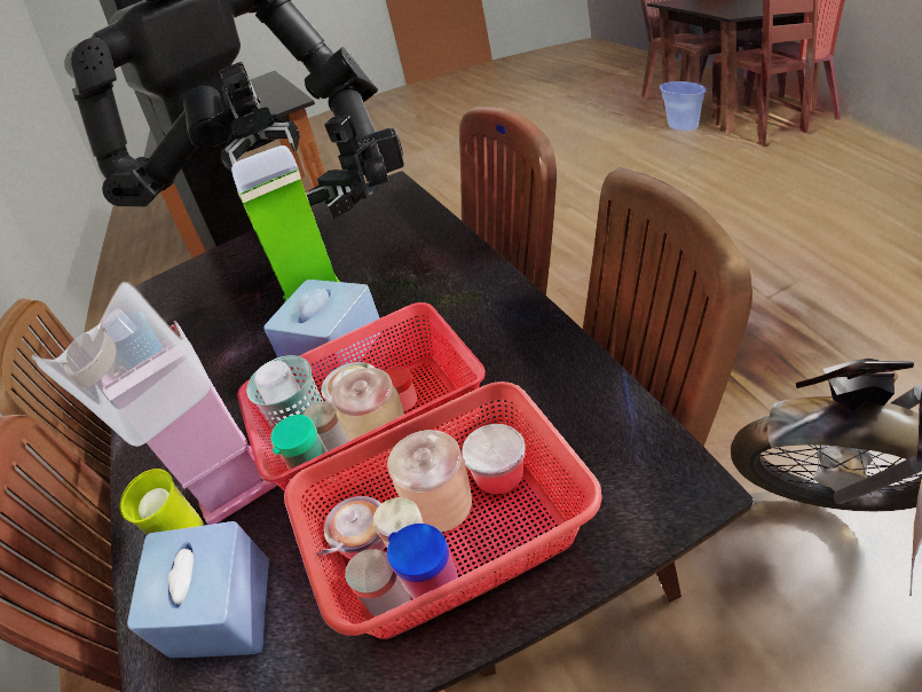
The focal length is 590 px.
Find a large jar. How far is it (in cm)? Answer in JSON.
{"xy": [422, 466], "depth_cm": 62.2}
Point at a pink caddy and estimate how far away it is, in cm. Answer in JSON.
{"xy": [132, 344], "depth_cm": 42.8}
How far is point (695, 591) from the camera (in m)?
1.227
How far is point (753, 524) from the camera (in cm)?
131.1
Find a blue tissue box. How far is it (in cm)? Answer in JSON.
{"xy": [192, 579], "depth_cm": 58.6}
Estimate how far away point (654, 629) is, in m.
1.187
